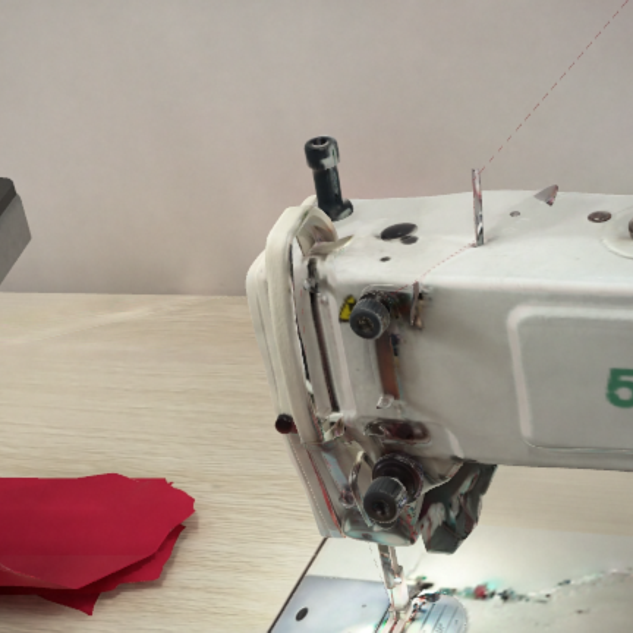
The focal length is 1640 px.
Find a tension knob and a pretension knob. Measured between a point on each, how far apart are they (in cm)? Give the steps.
Tension knob: pixel (377, 501), depth ≈ 71.4 cm
Pretension knob: pixel (371, 326), depth ≈ 67.8 cm
Offset in the image plane ≈ 7.7 cm
Depth offset = 71.4 − 67.8 = 3.6 cm
Total distance = √(offset in the image plane² + depth offset²) = √(7.7² + 3.6²) = 8.5 cm
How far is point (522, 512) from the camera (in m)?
0.896
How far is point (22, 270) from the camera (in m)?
1.284
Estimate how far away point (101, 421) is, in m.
1.083
